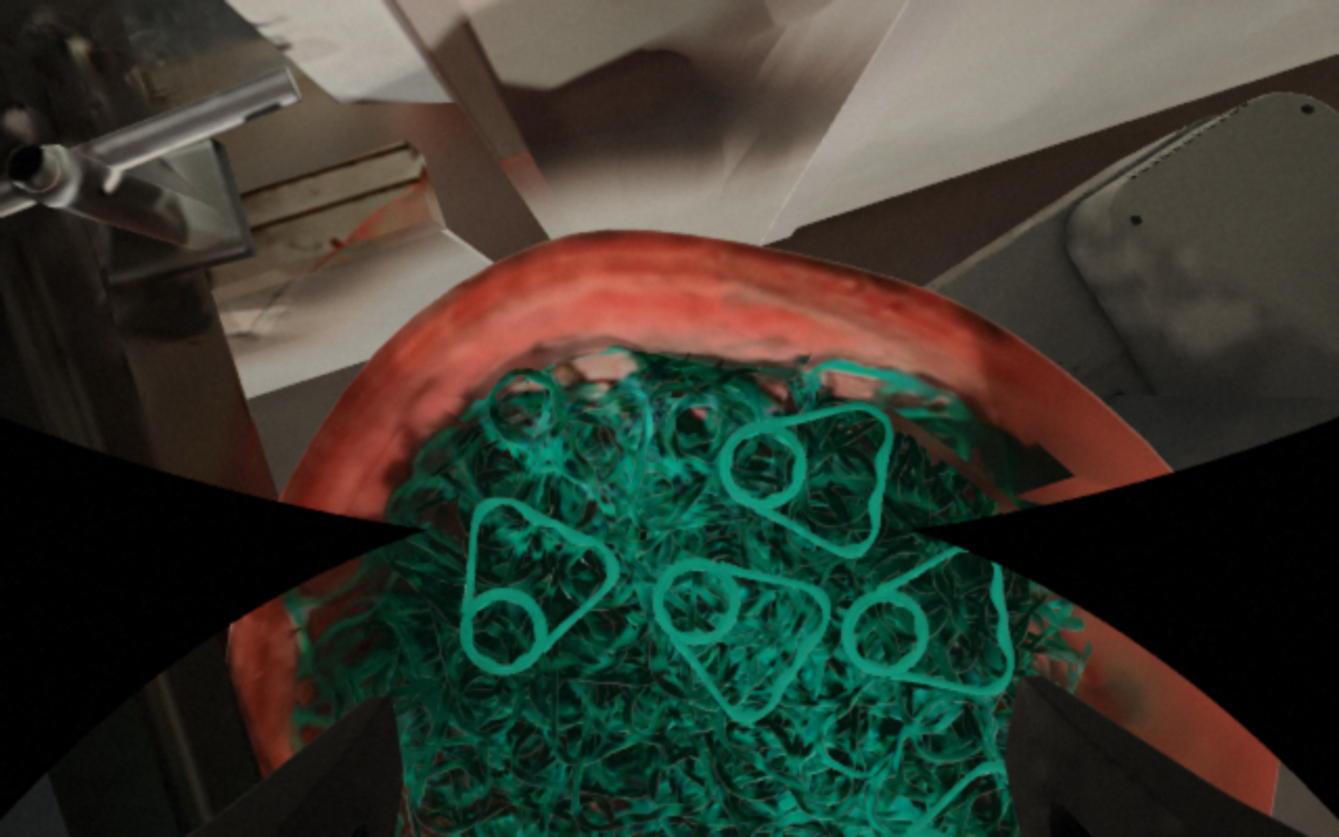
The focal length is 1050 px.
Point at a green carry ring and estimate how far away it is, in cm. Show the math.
Location: (733, 593)
Opposite edges: (661, 576), (798, 668)
Size in the image = √((798 − 661)² + (668 − 576)²) = 165 px
Real size ≈ 6.2 cm
Distance = focal length × real size / size in the image = 1050 × 6.2 / 165 = 39.5 cm
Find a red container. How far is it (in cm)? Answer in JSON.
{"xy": [509, 302], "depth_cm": 38.0}
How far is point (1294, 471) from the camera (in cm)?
1.6
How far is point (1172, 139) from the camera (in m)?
1.050
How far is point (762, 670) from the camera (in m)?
0.414
